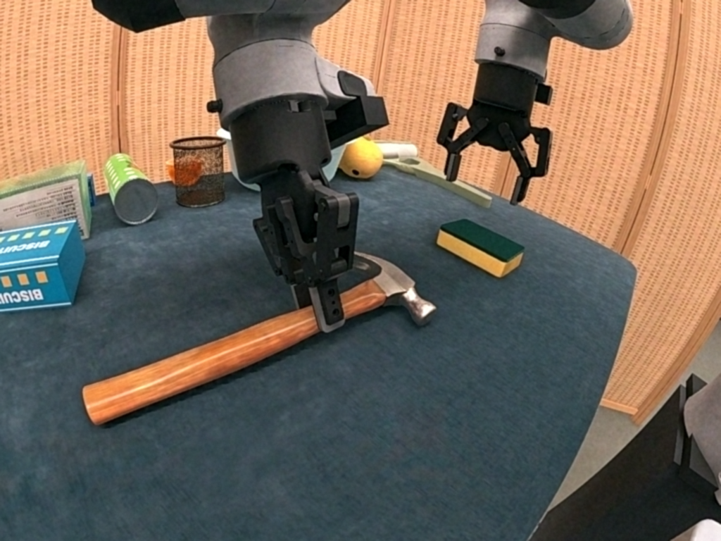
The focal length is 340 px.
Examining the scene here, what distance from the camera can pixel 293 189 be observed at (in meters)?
0.229

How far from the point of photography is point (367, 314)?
0.317 m

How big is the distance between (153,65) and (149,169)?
1.125 feet

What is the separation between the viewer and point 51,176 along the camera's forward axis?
29.9 centimetres

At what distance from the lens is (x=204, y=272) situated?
0.337m

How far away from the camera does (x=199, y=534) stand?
0.125 m

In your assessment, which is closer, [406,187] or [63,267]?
[63,267]

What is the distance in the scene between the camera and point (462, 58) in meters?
1.008

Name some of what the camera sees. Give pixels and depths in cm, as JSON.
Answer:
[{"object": "mesh pen holder", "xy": [193, 201], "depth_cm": 47.9}, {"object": "green chips can", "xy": [136, 196], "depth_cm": 39.6}, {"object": "light green lint roller", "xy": [403, 153], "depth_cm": 92.4}]

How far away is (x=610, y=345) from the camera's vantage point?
1.029 ft

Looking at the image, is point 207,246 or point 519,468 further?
point 207,246

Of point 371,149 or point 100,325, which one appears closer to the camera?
point 100,325

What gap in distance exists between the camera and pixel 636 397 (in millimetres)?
1010

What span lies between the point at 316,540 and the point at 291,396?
10.4cm

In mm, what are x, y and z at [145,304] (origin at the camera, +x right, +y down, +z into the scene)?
(-205, 33, 276)

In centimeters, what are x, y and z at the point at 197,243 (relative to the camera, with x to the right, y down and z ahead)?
(-20.5, -3.4, 39.0)

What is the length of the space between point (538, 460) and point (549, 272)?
0.337 meters

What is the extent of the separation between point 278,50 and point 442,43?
1119 mm
